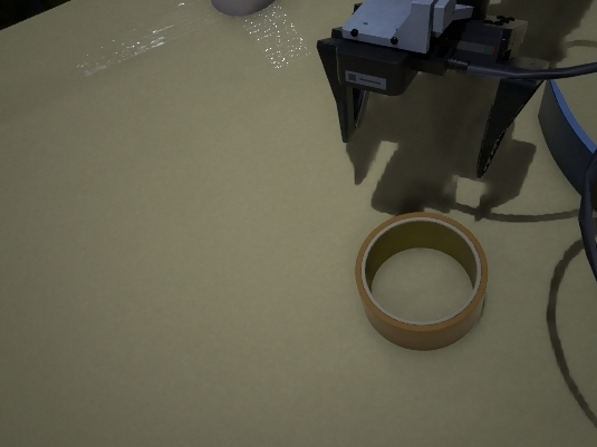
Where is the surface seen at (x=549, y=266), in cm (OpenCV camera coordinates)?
(18.7, 3.3, 48.3)

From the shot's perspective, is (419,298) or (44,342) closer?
(419,298)

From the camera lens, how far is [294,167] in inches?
22.23

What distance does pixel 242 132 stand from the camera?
593 mm

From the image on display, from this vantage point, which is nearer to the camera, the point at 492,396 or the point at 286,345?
the point at 492,396

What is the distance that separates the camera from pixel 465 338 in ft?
1.54

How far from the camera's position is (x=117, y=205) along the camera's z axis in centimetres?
58.2

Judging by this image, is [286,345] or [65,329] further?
[65,329]

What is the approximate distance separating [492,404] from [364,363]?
0.09 meters

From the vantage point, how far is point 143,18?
2.262 feet

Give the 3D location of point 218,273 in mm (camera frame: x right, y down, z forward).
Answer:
(-68, 42, 531)

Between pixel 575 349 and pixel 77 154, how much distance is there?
0.47 m

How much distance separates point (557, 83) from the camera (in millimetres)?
554

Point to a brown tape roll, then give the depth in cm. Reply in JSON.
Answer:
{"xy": [471, 255], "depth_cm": 45.6}

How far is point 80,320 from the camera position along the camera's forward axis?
0.54 m

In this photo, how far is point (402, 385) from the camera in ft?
1.52

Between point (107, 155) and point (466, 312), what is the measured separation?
1.221ft

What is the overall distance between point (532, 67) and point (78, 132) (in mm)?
437
